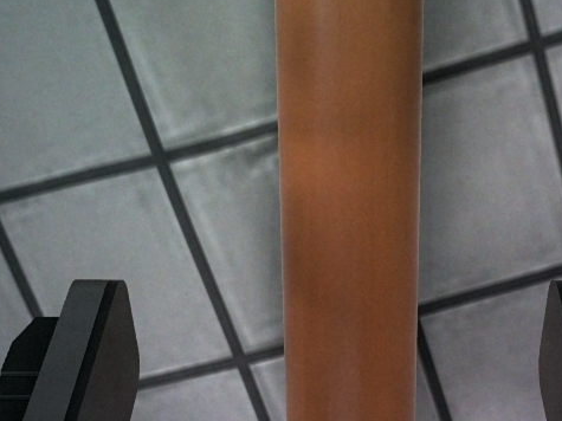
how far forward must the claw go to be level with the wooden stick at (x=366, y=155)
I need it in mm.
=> 31 mm
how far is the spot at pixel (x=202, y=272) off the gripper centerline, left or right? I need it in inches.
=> left: 1.1 in
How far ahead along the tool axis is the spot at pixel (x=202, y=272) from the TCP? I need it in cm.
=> 4.5 cm
